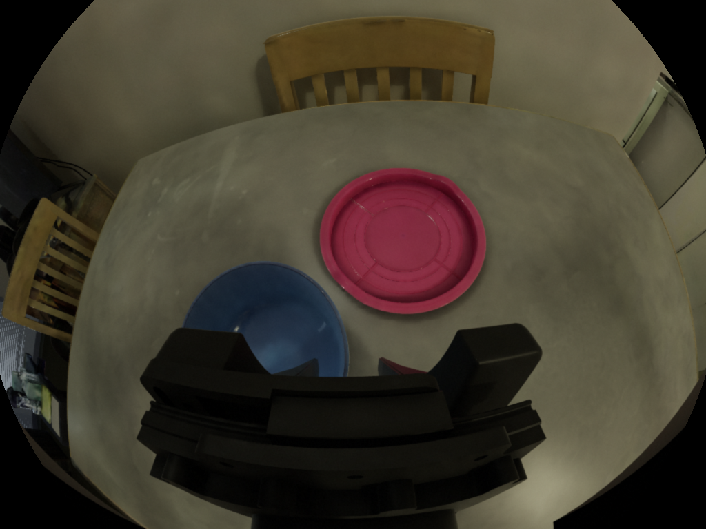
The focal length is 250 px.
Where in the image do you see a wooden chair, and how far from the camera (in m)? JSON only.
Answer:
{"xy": [77, 247], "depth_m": 0.517}

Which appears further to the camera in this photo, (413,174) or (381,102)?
(381,102)

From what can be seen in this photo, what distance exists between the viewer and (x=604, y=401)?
0.157m

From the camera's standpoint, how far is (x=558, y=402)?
0.174 meters

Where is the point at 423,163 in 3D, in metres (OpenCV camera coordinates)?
(0.094, -0.134, 0.312)

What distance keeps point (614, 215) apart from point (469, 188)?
271 mm

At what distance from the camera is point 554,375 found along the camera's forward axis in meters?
0.187

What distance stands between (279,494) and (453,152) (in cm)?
38.0

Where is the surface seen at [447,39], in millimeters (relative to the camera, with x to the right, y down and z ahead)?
(168, -399, 305)

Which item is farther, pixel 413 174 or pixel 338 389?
pixel 413 174

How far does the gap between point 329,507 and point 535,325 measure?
0.872ft

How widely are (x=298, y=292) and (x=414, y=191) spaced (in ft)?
0.594

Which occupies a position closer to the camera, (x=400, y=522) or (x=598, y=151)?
(x=400, y=522)

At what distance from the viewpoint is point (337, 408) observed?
3.6 centimetres

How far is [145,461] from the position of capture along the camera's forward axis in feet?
0.605

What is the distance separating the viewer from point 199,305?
0.636ft

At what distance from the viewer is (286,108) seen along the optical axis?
43.0 cm

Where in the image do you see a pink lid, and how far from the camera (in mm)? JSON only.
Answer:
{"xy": [416, 216], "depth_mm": 278}

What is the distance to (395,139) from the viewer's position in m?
0.338
